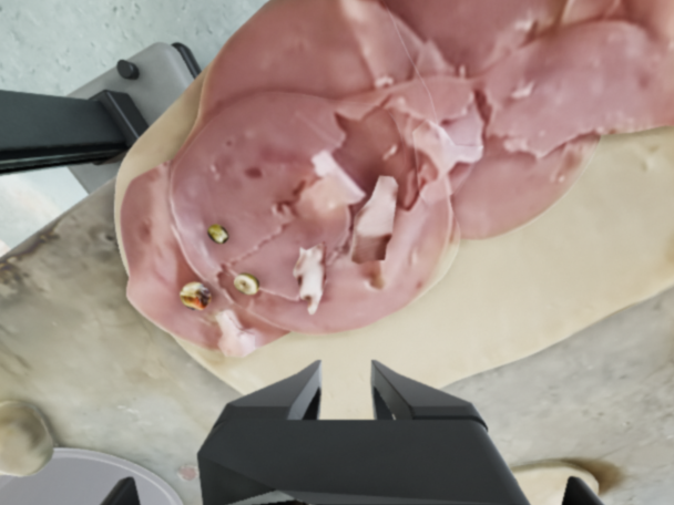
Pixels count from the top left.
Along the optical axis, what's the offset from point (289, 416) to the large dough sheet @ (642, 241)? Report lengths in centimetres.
About 9.7 centimetres.
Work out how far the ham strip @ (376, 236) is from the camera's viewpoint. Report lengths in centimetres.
About 16.5 centimetres.
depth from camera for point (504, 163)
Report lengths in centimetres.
About 15.7 centimetres.
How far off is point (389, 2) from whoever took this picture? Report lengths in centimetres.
About 13.3 centimetres.
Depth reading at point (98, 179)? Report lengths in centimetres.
About 92.0 centimetres.
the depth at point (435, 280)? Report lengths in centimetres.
About 18.0 centimetres.
